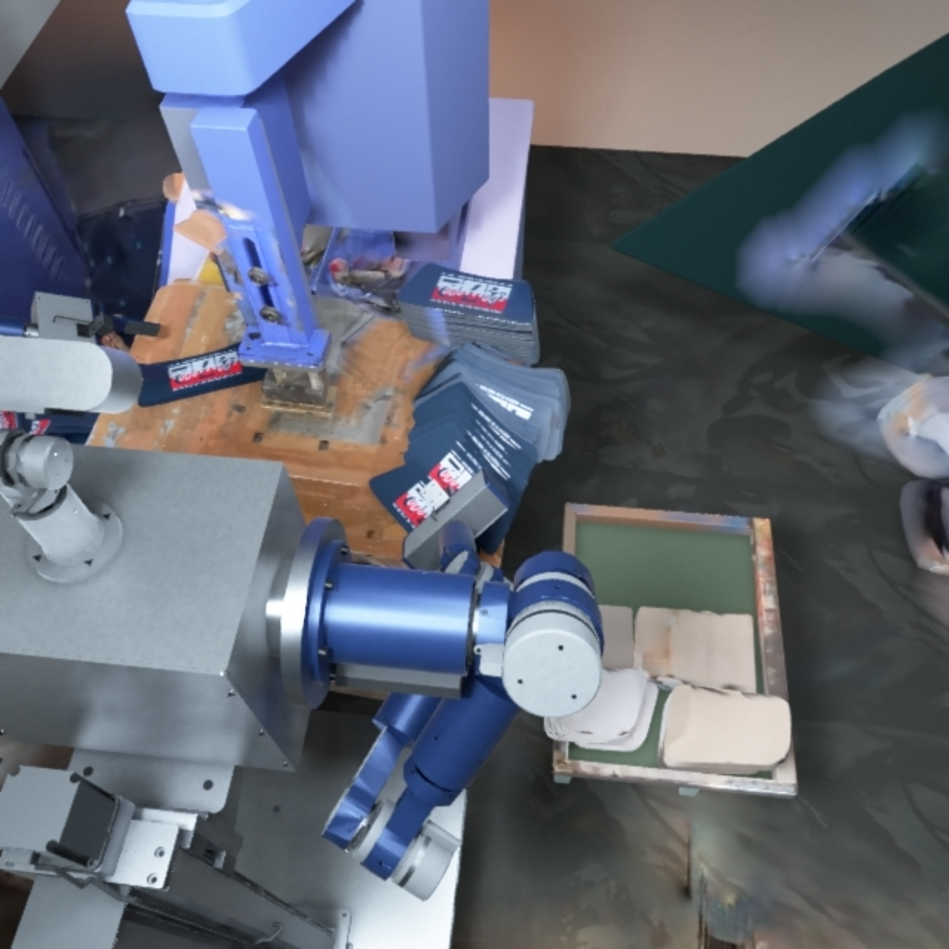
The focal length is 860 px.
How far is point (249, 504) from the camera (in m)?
0.67
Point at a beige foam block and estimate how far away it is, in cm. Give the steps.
Location: (699, 724)
Opposite edges: (665, 721), (790, 735)
Size in the image = √((790 − 665)² + (735 − 721)²) = 126 px
True size ≈ 19.5 cm
Depth = focal length × true size / size in the image = 860 × 19.5 / 126 = 133.1 cm
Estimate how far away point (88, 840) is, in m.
0.65
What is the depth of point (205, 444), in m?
1.37
